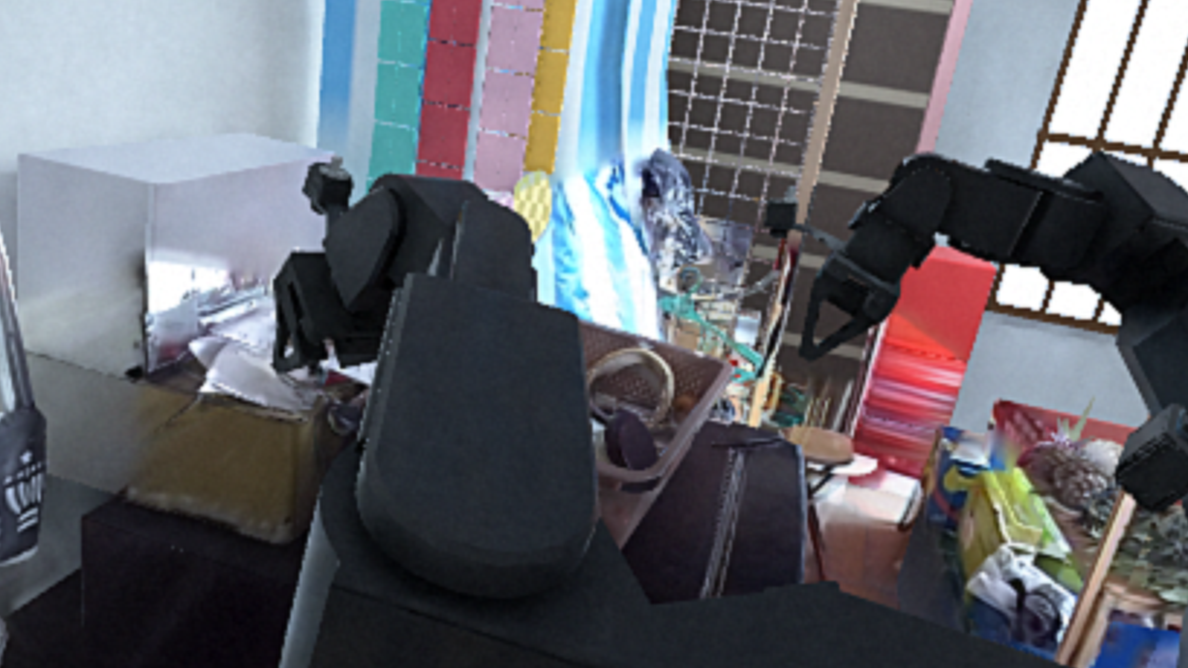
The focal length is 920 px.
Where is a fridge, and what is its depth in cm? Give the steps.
Location: (765, 471)
Endpoints: (731, 516), (807, 522)
Size in pixels = √((807 - 731)² + (522 - 516)²) = 76 px
Physical size ≈ 7.4 cm
Depth = focal length × physical size / size in pixels = 920 × 7.4 / 76 = 89.6 cm
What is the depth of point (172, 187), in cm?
64.7
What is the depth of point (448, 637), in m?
0.276
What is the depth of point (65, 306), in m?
0.680
